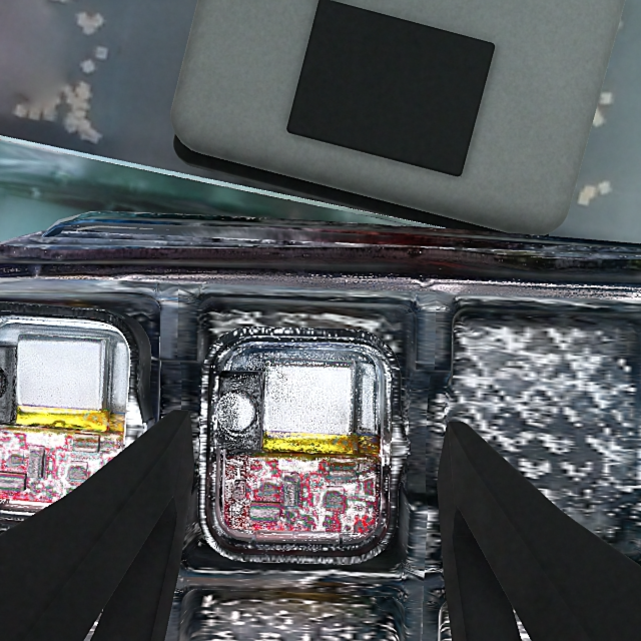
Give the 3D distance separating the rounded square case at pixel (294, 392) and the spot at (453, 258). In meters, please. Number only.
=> 0.043
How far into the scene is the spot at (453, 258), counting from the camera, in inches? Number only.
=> 5.6
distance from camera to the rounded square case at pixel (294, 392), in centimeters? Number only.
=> 13.4
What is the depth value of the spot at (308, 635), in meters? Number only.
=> 0.138
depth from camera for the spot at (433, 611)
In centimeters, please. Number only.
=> 13.1
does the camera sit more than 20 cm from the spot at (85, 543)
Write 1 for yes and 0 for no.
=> 0
